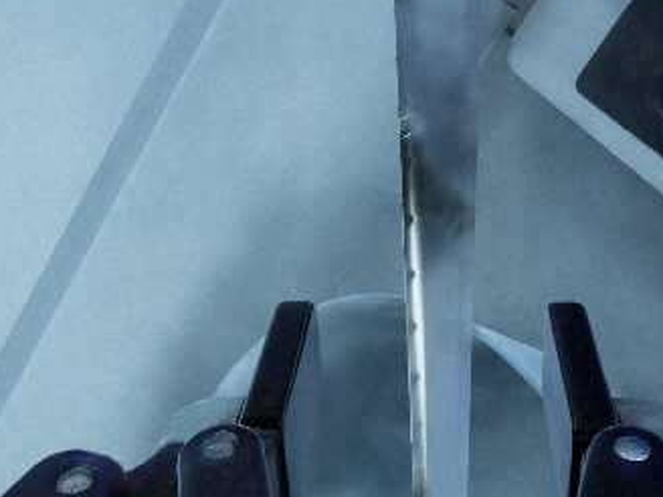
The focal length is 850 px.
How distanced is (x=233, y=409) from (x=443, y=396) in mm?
73

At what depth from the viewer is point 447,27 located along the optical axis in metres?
0.170

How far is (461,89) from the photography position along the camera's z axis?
176mm

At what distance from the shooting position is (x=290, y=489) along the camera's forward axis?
5.46 inches

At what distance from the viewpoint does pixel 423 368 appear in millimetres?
196

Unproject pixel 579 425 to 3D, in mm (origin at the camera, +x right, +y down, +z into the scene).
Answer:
(37, 27, 126)

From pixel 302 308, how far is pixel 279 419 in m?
0.031

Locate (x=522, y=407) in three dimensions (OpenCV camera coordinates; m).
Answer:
(0.059, 0.049, 0.261)

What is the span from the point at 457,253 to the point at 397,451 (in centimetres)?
12.5

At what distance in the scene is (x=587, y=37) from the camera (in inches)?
9.91

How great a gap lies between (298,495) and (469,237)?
0.230 feet

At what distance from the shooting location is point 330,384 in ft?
0.912

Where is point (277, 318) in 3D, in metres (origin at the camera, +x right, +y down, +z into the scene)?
(-0.009, 0.013, 0.157)

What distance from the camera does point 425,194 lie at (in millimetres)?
182

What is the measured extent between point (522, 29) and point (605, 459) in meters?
0.189

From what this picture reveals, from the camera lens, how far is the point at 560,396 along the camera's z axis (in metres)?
0.139

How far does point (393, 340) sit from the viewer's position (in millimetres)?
260
